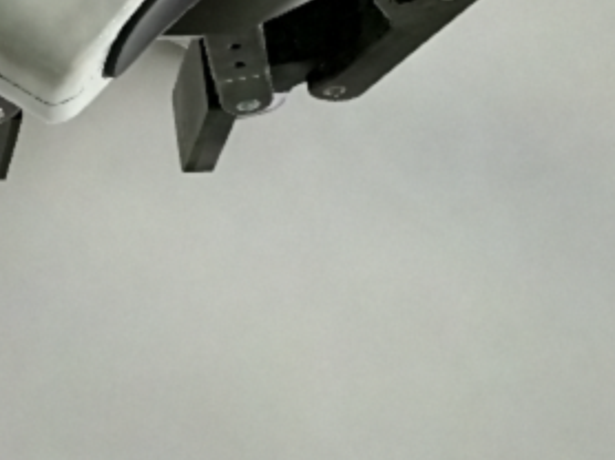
- camera range to the spot at (193, 330): 61.2 centimetres.
- farther from camera (the spot at (532, 155) vs the spot at (197, 47)): The spot at (532, 155).
- distance the spot at (80, 436) to the spot at (472, 425): 10.7 centimetres.
- the spot at (80, 436) z distance from camera: 57.8 centimetres.
